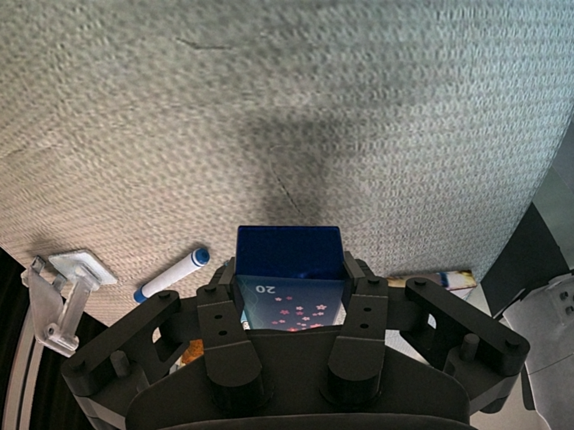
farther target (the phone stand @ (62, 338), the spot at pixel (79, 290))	spot at pixel (79, 290)
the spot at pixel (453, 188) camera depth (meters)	0.193
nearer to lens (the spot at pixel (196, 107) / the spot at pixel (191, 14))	spot at pixel (191, 14)
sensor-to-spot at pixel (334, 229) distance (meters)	0.148
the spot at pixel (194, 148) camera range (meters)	0.163
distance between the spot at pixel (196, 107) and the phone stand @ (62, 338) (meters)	0.254
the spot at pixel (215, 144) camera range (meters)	0.162
